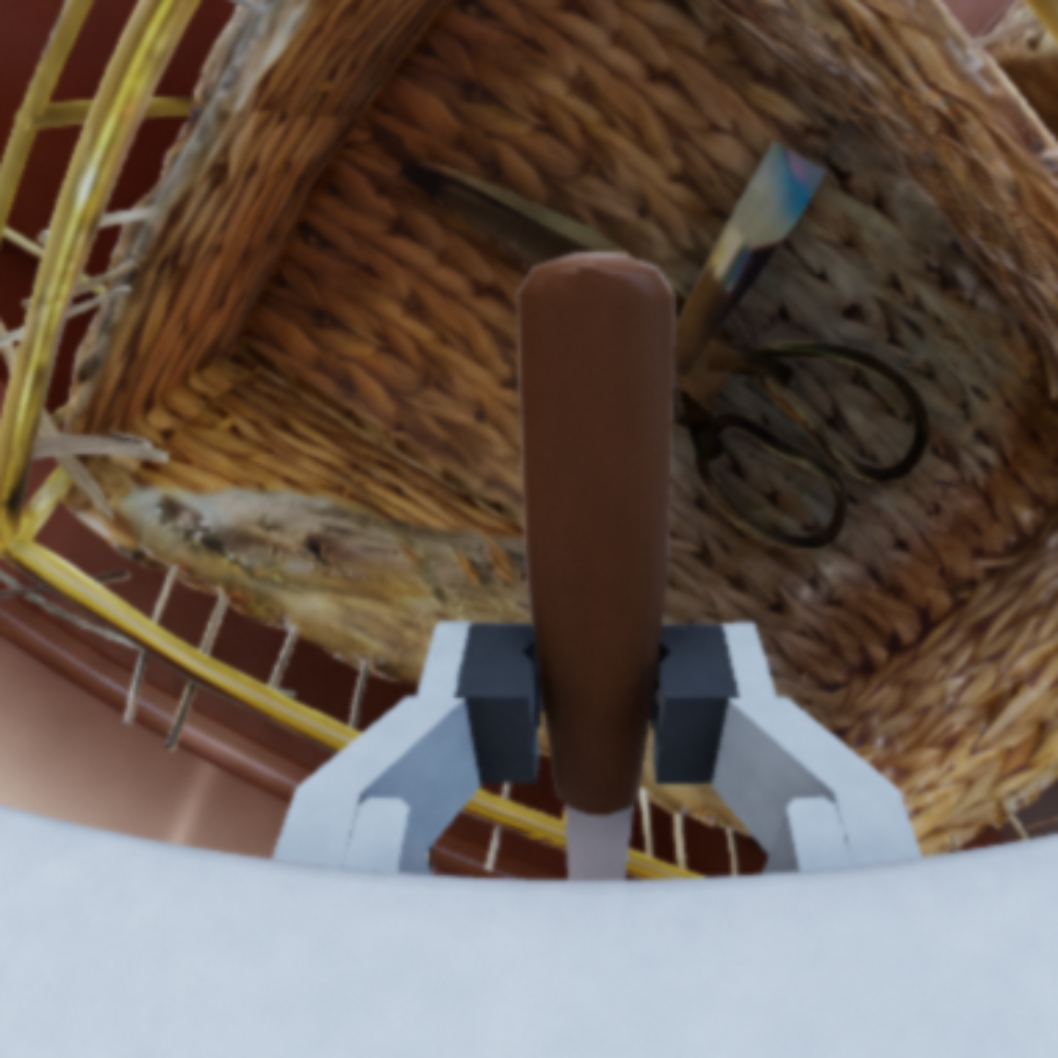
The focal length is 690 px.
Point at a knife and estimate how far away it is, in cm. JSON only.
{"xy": [591, 364], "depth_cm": 6.8}
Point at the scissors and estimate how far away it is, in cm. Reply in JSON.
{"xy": [754, 361], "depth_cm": 26.5}
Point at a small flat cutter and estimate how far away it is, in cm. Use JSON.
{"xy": [729, 267], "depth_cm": 24.4}
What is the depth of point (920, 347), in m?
0.278
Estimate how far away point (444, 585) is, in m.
0.254
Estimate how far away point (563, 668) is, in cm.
9.3
